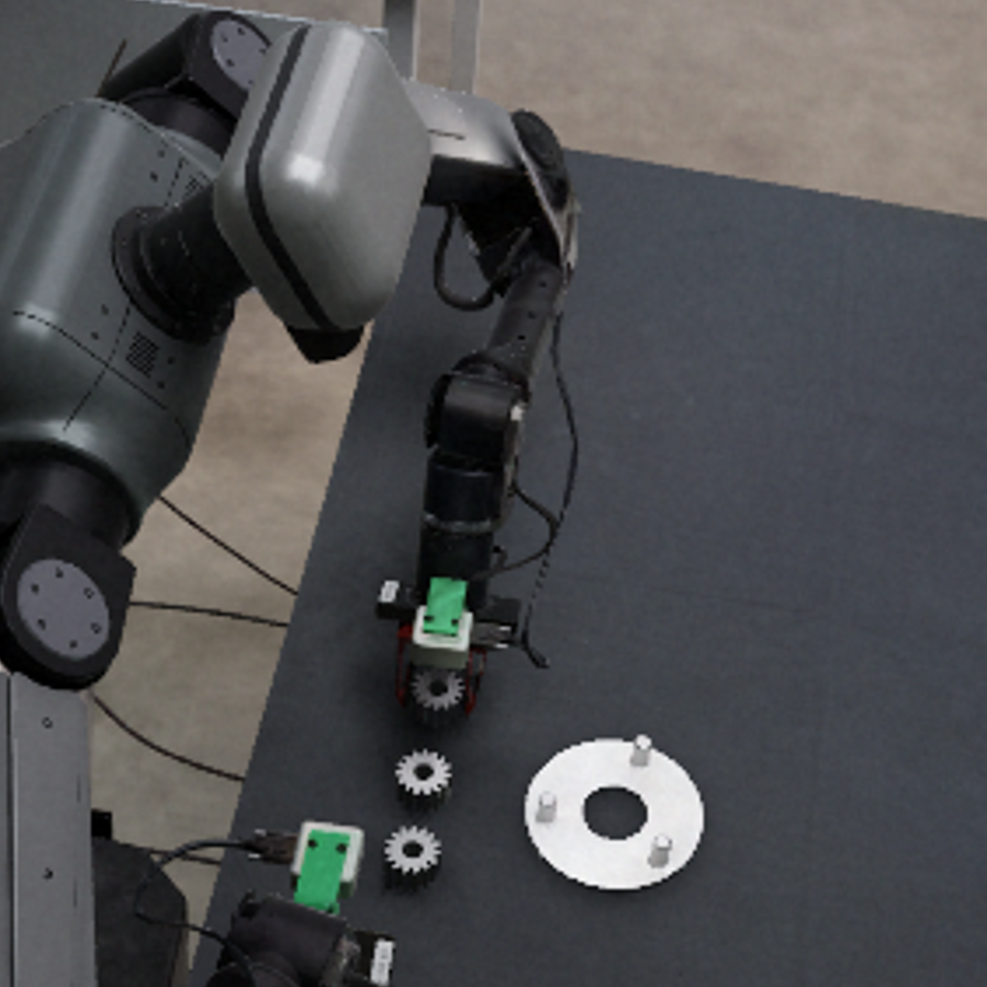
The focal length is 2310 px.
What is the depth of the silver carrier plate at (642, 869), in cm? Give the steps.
Real size: about 13.7 cm
Opposite edges: (525, 829), (699, 805)
Size in pixels = sqrt((699 - 525)^2 + (829 - 805)^2) = 176 px
Depth = focal length * real size / size in pixels = 2310 * 13.7 / 176 = 179.8 cm
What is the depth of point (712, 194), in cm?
232.4
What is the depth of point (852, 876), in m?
1.785
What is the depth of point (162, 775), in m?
2.814
